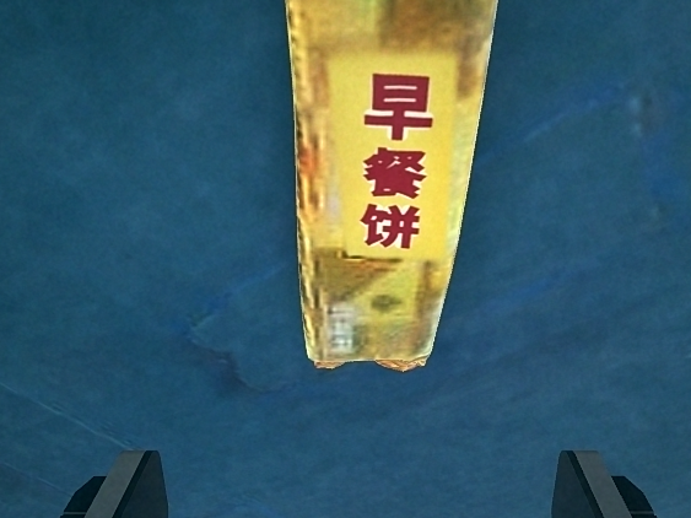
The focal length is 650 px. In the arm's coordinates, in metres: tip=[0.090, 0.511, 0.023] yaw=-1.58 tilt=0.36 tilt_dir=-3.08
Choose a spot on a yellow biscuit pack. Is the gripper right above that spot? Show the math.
Yellow biscuit pack: at (389, 117)
Going straight down, the gripper lands at: (355, 200)
Error right in the picture ≈ 0.011 m
Error up in the picture ≈ 0.031 m
Picture right, in the arm's axes = (cos(yaw), sin(yaw)) = (cos(-1.58), sin(-1.58)) = (-0.009, -1.000)
Picture up, in the arm's axes = (-sin(yaw), cos(yaw)) = (1.000, -0.009)
Move = error right × picture right + error up × picture up = 0.011 × (-0.009, -1.000) + 0.031 × (1.000, -0.009) = (0.031, -0.011) m
Goal = tip + move = (0.090, 0.511) + (0.031, -0.011) = (0.121, 0.500) m
Distance to move = √(0.031² + (-0.011)²) = 0.033 m
Lined up (within 0.02 m)? 0.033 ≥ 0.02, so no
